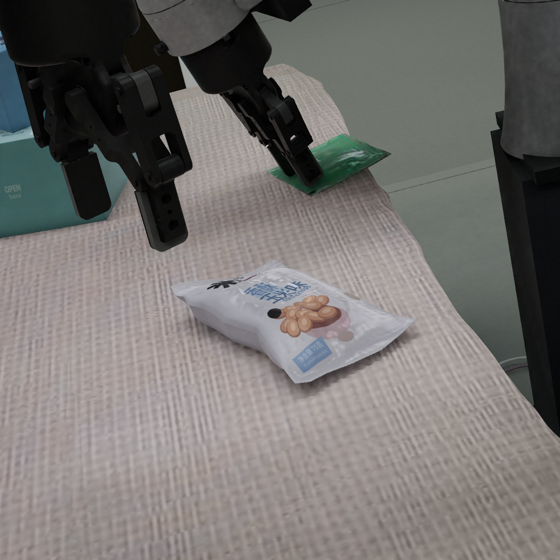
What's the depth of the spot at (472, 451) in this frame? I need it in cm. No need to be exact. 79 centimeters
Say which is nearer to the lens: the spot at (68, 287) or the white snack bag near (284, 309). The white snack bag near (284, 309)
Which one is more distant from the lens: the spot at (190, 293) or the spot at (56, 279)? The spot at (56, 279)
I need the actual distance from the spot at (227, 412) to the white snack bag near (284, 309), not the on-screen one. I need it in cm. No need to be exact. 9 centimeters
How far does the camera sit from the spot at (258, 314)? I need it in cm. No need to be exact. 95 centimeters
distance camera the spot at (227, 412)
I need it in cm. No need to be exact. 90 centimeters
